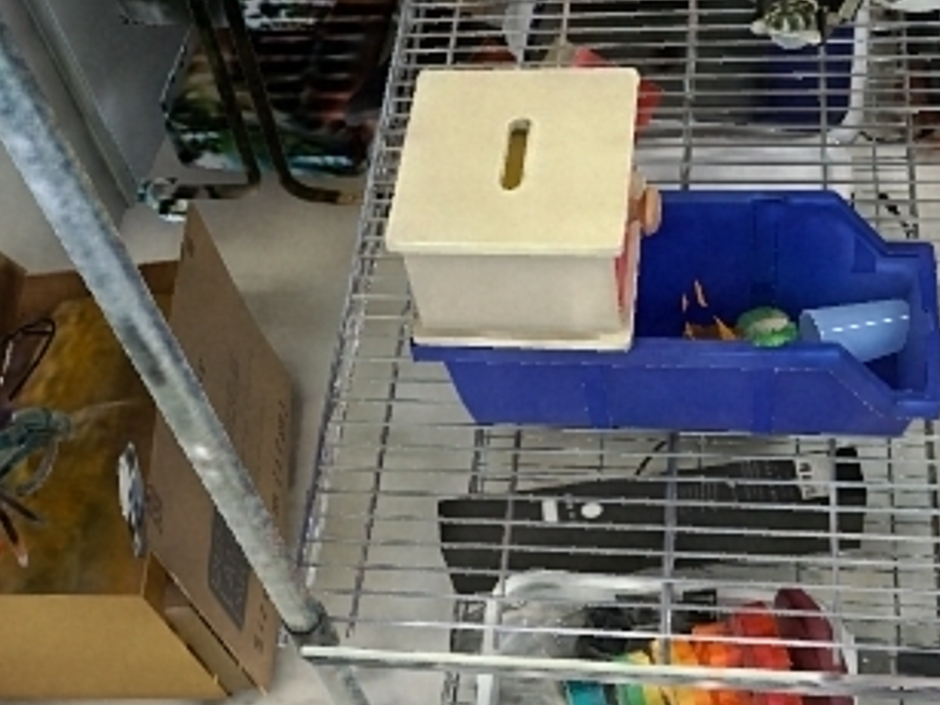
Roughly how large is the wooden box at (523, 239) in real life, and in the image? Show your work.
Actual size ≈ 18.2 cm
Edge pixels: (523, 70), (523, 345)
Size in the image = 345 − 70 = 275 px
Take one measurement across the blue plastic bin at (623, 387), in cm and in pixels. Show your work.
Actual size ≈ 17.4 cm
Edge pixels: (678, 190), (678, 429)
Size in the image = 429 − 190 = 239 px
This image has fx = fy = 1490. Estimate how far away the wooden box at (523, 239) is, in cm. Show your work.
Depth = focal length × actual size ÷ size in the image = 1490 × 18.2 ÷ 275 = 98.6 cm
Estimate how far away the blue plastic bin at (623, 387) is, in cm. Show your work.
Depth = focal length × actual size ÷ size in the image = 1490 × 17.4 ÷ 239 = 108.5 cm
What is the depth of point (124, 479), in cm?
142.5
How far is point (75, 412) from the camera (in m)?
1.779
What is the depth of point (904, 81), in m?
2.036
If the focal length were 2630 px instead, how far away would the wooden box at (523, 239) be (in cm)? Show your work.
Depth = focal length × actual size ÷ size in the image = 2630 × 18.2 ÷ 275 = 174.1 cm
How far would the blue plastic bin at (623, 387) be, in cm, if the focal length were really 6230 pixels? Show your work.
Depth = focal length × actual size ÷ size in the image = 6230 × 17.4 ÷ 239 = 453.6 cm
